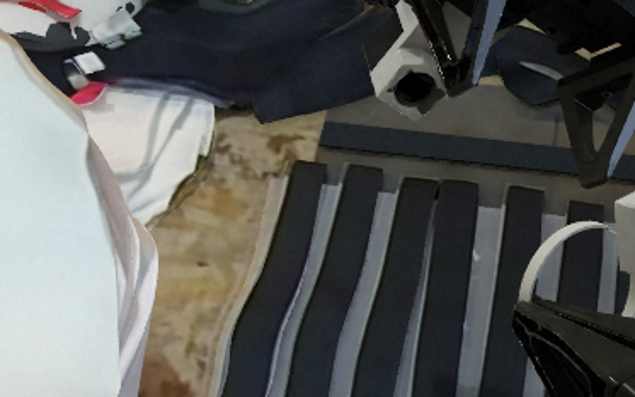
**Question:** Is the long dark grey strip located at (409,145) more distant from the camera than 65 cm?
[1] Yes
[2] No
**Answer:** [1]

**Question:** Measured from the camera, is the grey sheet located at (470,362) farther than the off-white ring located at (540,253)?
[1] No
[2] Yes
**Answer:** [2]

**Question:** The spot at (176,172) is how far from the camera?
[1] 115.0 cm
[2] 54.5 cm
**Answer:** [1]

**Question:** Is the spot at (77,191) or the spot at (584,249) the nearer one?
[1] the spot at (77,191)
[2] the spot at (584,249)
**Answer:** [1]

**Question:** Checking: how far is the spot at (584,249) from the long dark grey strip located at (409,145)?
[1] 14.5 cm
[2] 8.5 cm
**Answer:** [1]

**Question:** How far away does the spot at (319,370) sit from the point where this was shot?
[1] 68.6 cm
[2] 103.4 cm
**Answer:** [2]

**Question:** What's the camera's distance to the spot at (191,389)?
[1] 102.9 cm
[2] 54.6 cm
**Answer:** [1]

